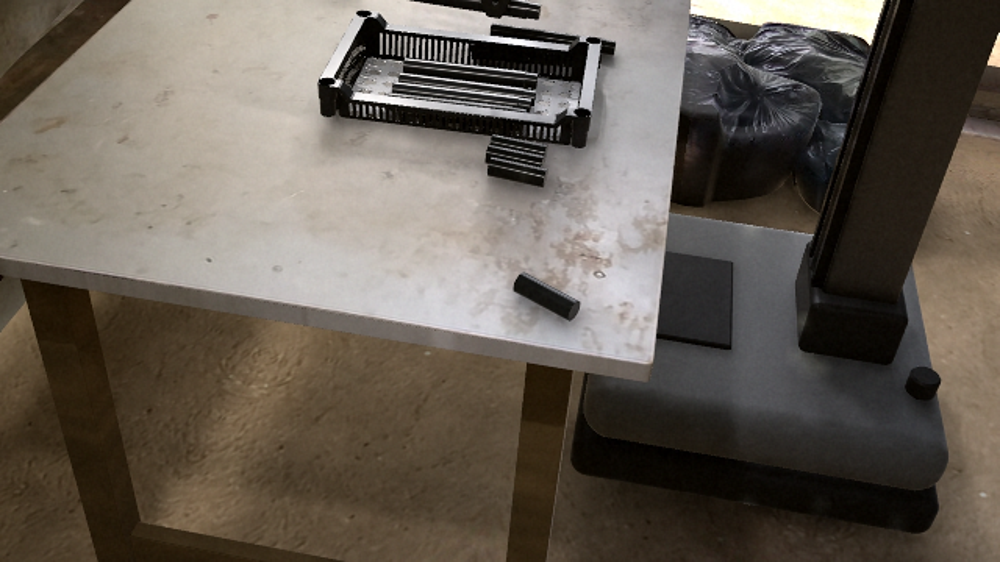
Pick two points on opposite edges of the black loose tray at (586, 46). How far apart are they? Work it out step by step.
Real span ≈ 25.7 cm
Edges: (330, 60), (595, 93)
Span in pixels = √((595 − 330)² + (93 − 60)²) = 267 px
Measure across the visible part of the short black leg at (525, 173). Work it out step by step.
Real span ≈ 5.5 cm
Edges: (487, 165), (546, 178)
Span in pixels = √((546 − 487)² + (178 − 165)²) = 60 px
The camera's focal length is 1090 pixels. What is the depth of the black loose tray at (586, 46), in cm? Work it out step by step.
Distance from the camera = focal length × real span ÷ span in pixels = 1090 × 25.7 ÷ 267 = 104.9 cm
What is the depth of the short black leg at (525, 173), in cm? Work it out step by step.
Distance from the camera = focal length × real span ÷ span in pixels = 1090 × 5.5 ÷ 60 = 99.9 cm
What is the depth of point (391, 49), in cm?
114.7
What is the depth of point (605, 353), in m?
0.815
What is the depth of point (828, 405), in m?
1.427
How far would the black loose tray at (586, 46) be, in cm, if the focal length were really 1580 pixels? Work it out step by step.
Distance from the camera = focal length × real span ÷ span in pixels = 1580 × 25.7 ÷ 267 = 152.1 cm
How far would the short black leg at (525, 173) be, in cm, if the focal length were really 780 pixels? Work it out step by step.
Distance from the camera = focal length × real span ÷ span in pixels = 780 × 5.5 ÷ 60 = 71.5 cm
